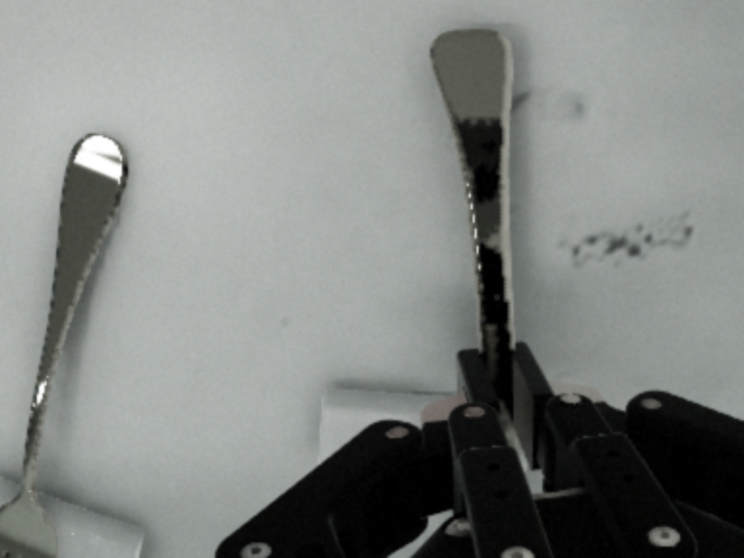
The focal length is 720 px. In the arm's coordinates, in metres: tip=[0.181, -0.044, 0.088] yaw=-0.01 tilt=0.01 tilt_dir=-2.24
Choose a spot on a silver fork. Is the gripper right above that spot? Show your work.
Silver fork: pixel (101, 171)
Spot straight below the gripper: (478, 342)
Gap right in the image ≈ -0.113 m
Gap up in the image ≈ 0.068 m
Image right, in the arm's axes = (cos(yaw), sin(yaw)) = (cos(-0.01), sin(-0.01)) = (1.000, -0.010)
Image up, in the arm's axes = (-sin(yaw), cos(yaw)) = (0.010, 1.000)
Move = gap right · image right + gap up · image up = -0.113 · (1.000, -0.010) + 0.068 · (0.010, 1.000) = (-0.112, 0.069) m
Target = tip + move = (0.181, -0.044) + (-0.112, 0.069) = (0.069, 0.025) m
Distance to move = √((-0.112)² + 0.069²) = 0.132 m
Lined up (within 0.02 m)? 0.132 ≥ 0.02, so no
